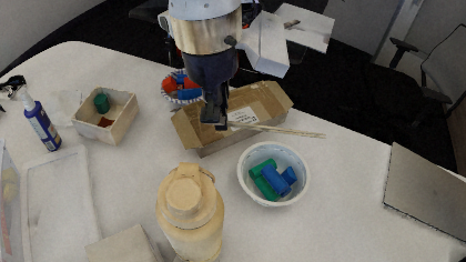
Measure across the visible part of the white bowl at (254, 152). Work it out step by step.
True size: about 15.4 cm
Edges: (237, 173), (310, 173)
Apparent size = 310 - 237 = 73 px
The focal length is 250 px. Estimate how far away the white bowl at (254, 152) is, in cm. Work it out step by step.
Depth = focal length * true size / apparent size = 250 * 15.4 / 73 = 52.7 cm
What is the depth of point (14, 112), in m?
0.518
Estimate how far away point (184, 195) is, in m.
0.241
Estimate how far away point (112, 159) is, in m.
0.517
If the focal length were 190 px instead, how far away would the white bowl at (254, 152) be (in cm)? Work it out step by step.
Depth = focal length * true size / apparent size = 190 * 15.4 / 73 = 40.1 cm
